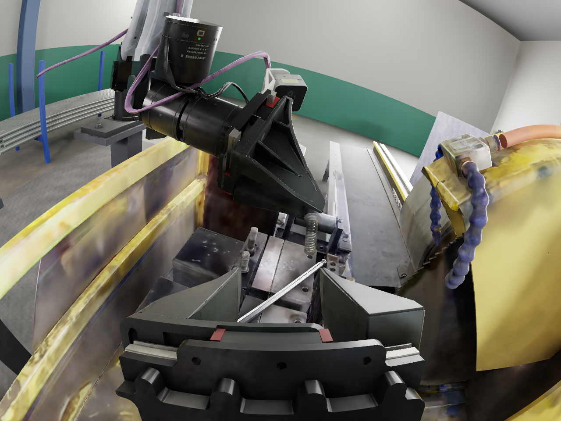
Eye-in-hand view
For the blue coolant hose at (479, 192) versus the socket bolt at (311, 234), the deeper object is the socket bolt.
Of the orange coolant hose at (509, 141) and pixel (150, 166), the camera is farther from pixel (150, 166).
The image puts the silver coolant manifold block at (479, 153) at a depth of 172 mm.
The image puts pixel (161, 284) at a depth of 301 mm.
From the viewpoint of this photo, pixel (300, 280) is 337 mm away.
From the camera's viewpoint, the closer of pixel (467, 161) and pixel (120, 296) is pixel (467, 161).
